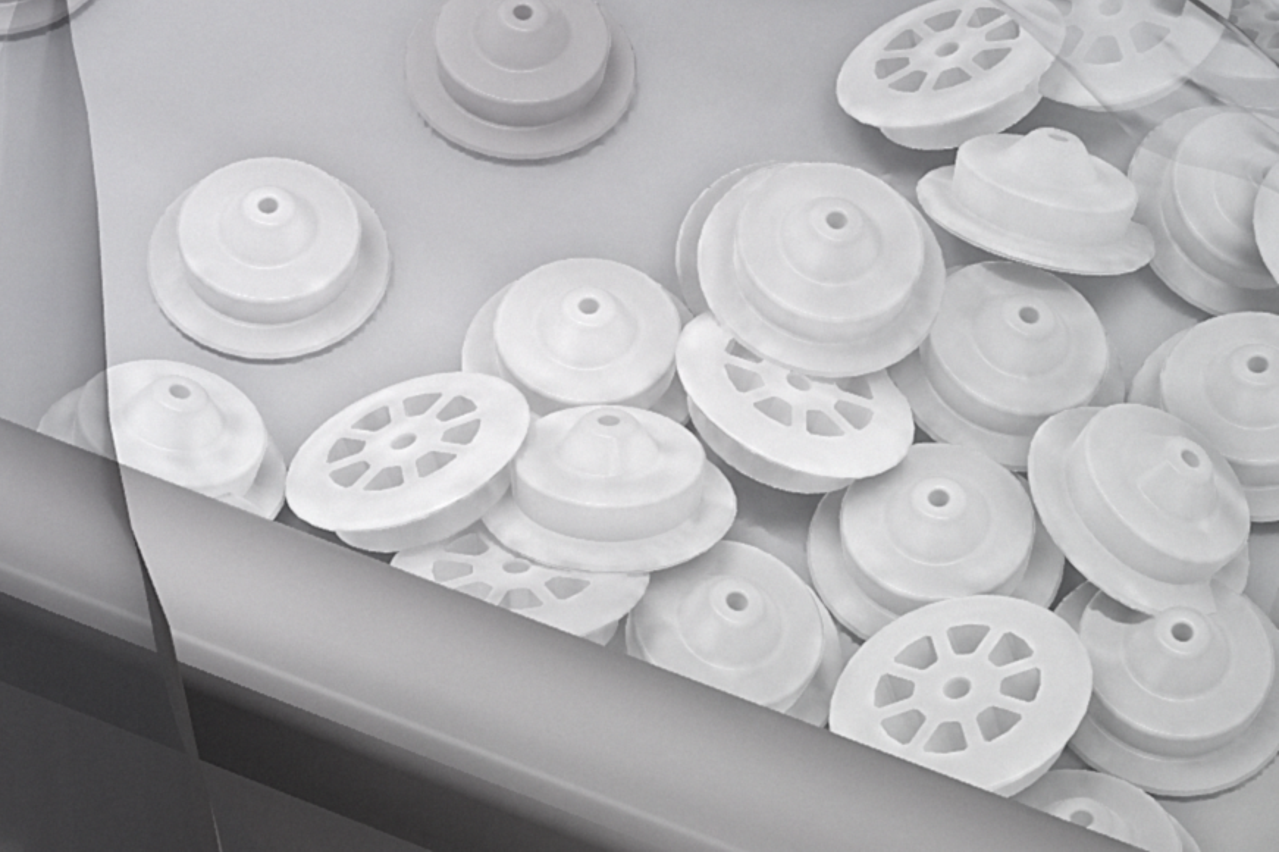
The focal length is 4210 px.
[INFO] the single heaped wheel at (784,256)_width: 2.8 centimetres
